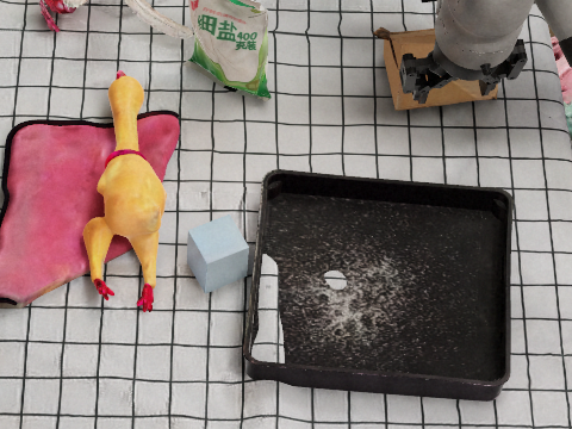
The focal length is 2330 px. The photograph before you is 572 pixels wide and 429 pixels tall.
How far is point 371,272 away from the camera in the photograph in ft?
8.37

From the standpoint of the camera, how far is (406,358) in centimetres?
247.2

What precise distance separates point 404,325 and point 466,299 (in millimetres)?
79

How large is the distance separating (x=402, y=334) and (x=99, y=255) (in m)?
0.34

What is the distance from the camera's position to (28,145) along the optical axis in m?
2.65

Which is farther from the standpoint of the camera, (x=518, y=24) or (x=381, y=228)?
(x=381, y=228)

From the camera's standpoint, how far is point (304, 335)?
2.49m

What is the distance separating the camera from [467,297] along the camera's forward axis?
2.53 meters

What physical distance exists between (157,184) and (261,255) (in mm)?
138

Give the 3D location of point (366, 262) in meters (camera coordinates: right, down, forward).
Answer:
(0.088, 0.053, 2.559)

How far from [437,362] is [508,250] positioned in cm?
15.7

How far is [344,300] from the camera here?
8.273 ft

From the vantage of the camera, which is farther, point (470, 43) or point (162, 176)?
point (162, 176)

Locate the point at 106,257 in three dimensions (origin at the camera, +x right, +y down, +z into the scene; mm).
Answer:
(-197, 48, 2549)

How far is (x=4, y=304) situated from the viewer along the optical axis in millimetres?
2498

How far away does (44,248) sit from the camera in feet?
8.34

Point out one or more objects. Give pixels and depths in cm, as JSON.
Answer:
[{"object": "light blue cube", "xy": [210, 250], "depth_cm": 250.2}, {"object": "orange rubber chicken", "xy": [130, 190], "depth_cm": 252.2}, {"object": "black tray", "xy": [433, 315], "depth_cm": 251.3}]
